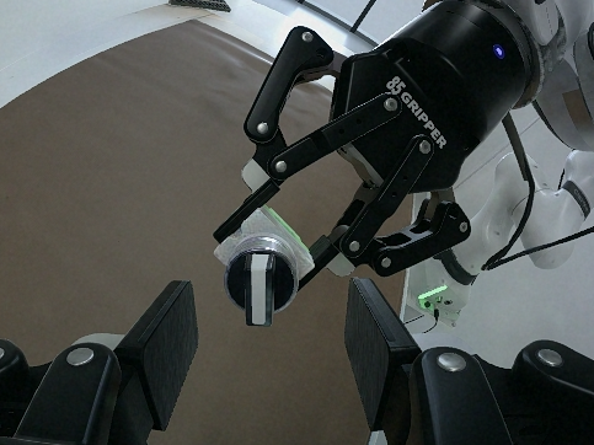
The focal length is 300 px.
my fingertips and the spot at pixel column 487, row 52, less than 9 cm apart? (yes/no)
no

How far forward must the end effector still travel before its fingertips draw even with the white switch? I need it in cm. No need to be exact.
approx. 1 cm

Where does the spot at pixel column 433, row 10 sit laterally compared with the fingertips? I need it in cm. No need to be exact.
right: 8 cm

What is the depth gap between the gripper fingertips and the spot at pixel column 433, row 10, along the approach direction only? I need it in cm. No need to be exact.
approx. 5 cm

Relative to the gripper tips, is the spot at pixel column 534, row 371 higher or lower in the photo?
lower

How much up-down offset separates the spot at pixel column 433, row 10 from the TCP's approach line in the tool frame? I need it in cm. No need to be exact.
up: 13 cm

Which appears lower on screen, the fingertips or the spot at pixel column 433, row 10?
the fingertips

